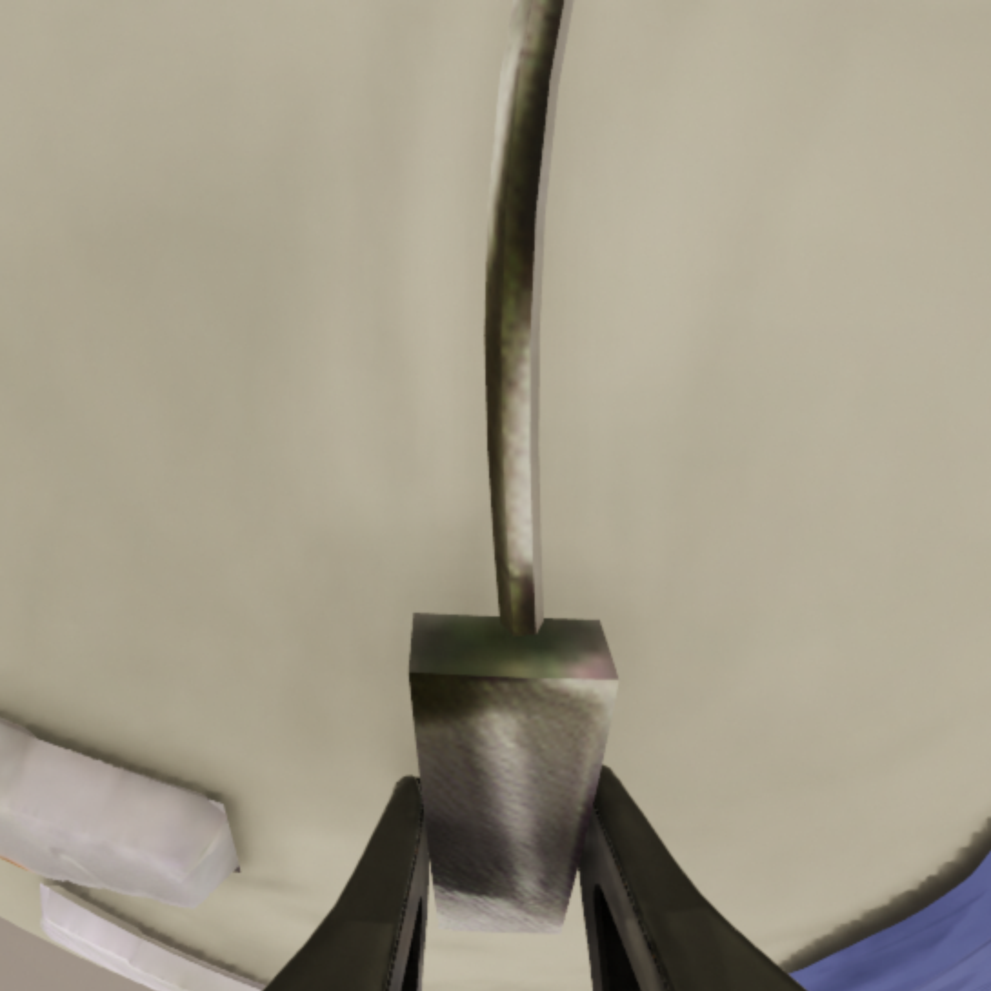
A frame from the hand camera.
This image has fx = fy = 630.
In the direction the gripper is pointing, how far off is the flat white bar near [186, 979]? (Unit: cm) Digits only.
0.9
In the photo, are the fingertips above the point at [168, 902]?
yes
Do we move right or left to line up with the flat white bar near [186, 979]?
left
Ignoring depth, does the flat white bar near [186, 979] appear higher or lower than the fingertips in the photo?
lower
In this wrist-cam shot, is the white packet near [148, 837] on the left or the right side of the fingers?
left
